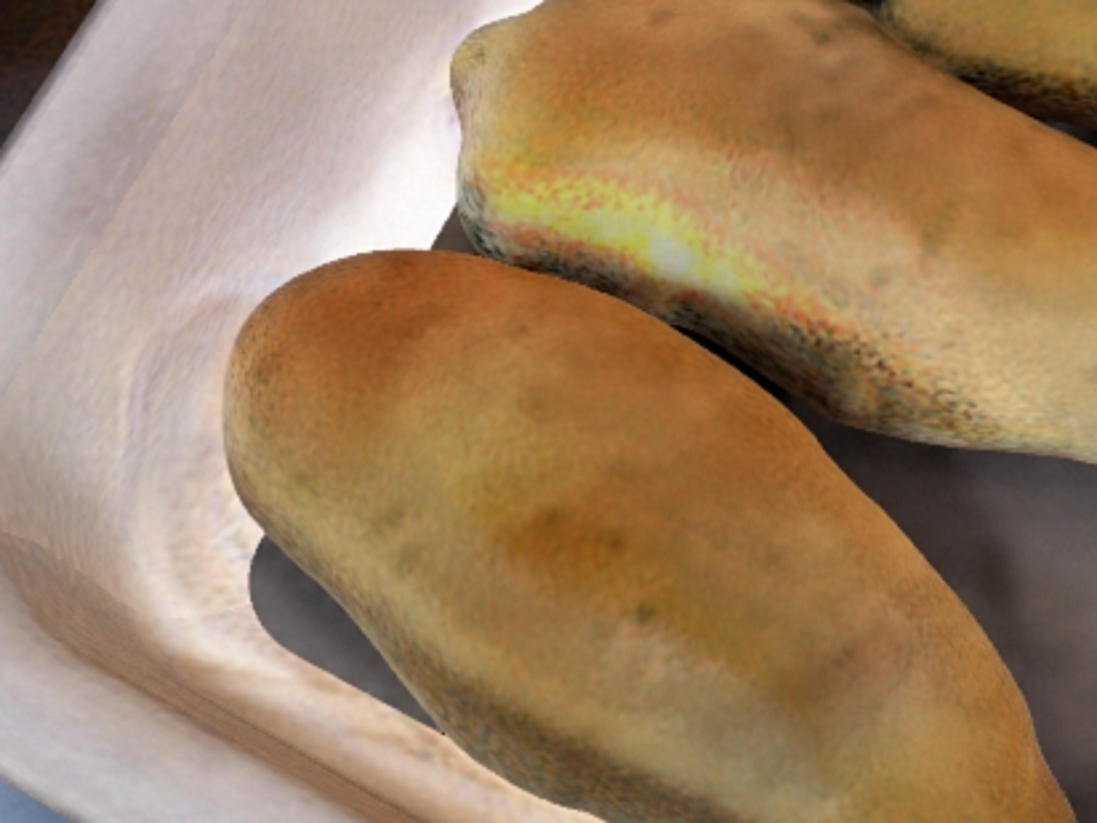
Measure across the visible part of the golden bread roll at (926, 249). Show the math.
True size ≈ 5.5 cm
Edges: (844, 425), (996, 101)
Apparent size = sqrt((996 - 844)^2 + (425 - 101)^2) = 358 px
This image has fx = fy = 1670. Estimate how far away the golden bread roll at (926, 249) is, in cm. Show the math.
Depth = focal length * true size / apparent size = 1670 * 5.5 / 358 = 25.7 cm
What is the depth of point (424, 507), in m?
0.227
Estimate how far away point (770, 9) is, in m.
0.261
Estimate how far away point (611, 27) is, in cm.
26.4
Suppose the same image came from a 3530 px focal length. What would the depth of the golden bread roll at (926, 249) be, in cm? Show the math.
Depth = focal length * true size / apparent size = 3530 * 5.5 / 358 = 54.2 cm
